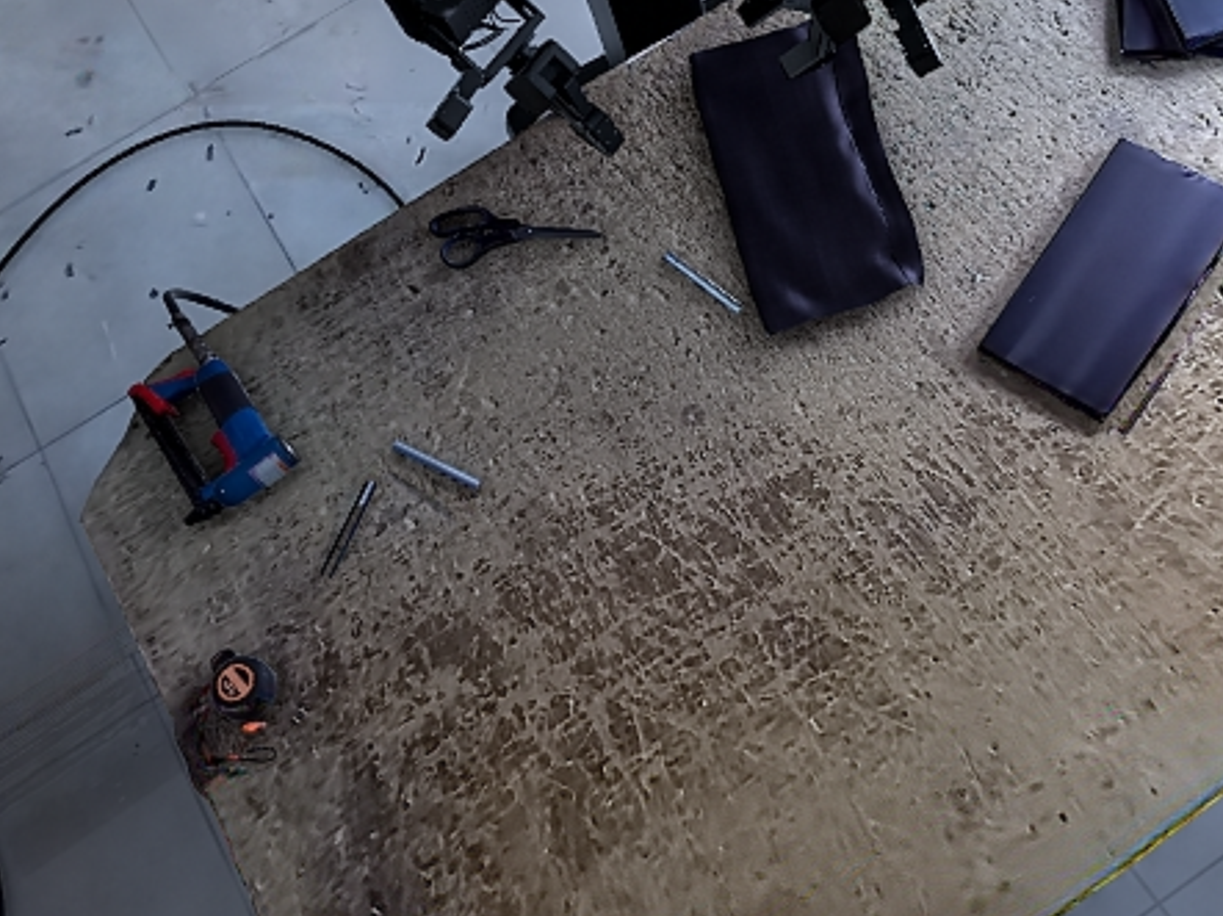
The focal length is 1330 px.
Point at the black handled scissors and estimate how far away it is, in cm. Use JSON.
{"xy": [507, 236], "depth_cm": 163.8}
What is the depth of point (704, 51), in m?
1.695
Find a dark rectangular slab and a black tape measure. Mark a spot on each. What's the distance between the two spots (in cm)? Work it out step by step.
Dark rectangular slab: pixel (1088, 291), depth: about 148.2 cm
Black tape measure: pixel (253, 690), depth: about 141.0 cm
Difference in the image plane: about 99.8 cm
Depth difference = 148.2 - 141.0 = 7.2 cm
Straight-line distance = sqrt(difference in the image plane^2 + depth difference^2) = sqrt(99.8^2 + 7.2^2) = 100.1 cm
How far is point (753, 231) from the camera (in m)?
1.579
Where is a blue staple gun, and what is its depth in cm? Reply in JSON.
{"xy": [261, 452], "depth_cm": 152.5}
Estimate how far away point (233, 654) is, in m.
1.441
